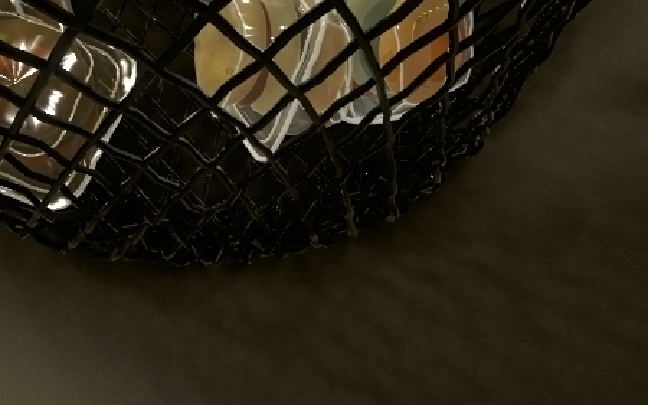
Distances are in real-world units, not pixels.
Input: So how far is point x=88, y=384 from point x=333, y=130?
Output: about 80 millimetres
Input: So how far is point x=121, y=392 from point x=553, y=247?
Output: about 98 millimetres
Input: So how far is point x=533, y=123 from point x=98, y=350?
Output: about 117 millimetres
